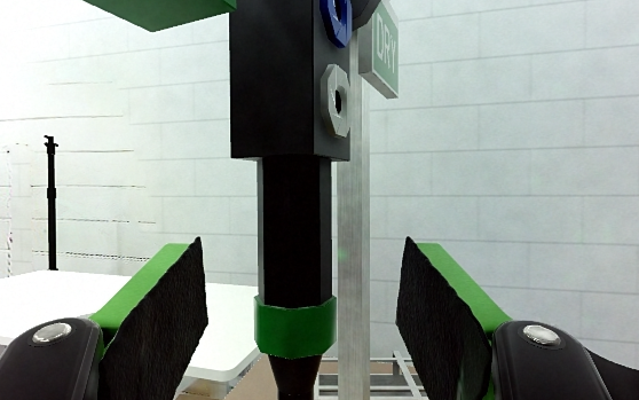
Q: How far does the spot at column 350, row 265 lie from the point of view of this shot?
[A] 16.5 cm
[B] 27.9 cm
A: [B]
Q: Of the two, the spot at column 352, row 384 and the spot at column 152, row 363, which is closest to the camera?
[A] the spot at column 352, row 384
[B] the spot at column 152, row 363
A: [B]
Q: At what distance from the camera does the spot at column 229, row 323 appear?
[A] 31.3 cm
[B] 56.7 cm
[C] 186.1 cm
[D] 102.7 cm
A: [D]
Q: Depth to the spot at column 291, row 164, please.
[A] 11.4 cm
[B] 18.6 cm
A: [A]
Q: closer one? the spot at column 29, row 275 / the spot at column 360, row 89
[A] the spot at column 360, row 89
[B] the spot at column 29, row 275
A: [A]
